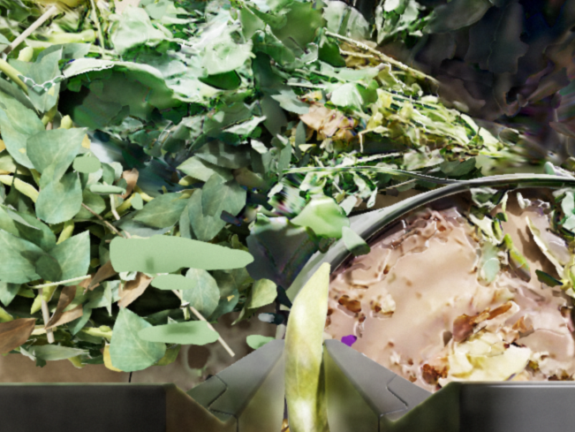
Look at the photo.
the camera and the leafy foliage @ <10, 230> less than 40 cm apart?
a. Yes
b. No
a.
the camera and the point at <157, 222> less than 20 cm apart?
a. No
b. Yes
a.
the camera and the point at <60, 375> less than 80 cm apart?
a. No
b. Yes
b.
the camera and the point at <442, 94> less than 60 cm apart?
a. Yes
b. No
a.
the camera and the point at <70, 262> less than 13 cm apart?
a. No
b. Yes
a.
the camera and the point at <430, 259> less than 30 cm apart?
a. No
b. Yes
b.
